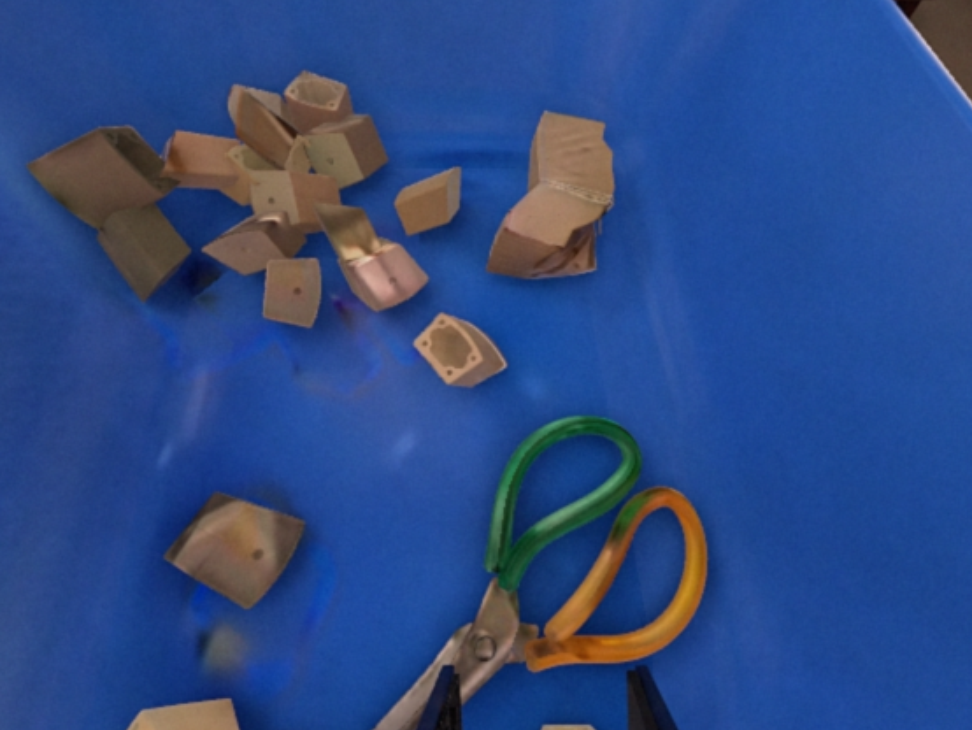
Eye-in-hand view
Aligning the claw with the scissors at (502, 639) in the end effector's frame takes 18 millimeters left and 16 millimeters down.
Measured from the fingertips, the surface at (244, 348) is 241 millimeters away.
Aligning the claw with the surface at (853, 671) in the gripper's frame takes 128 millimeters right and 16 millimeters down.
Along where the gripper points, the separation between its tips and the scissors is 62 millimeters.
